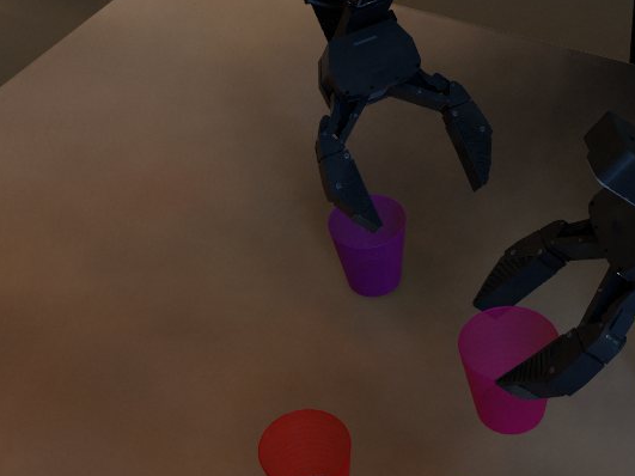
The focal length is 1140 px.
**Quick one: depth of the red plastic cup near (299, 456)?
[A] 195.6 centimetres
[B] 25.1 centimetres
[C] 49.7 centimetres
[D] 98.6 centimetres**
D

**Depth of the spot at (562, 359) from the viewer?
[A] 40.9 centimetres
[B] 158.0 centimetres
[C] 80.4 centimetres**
C

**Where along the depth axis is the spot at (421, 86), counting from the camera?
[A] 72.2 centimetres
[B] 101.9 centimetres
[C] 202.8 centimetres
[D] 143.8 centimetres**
B

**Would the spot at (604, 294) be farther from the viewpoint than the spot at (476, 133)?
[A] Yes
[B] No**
B

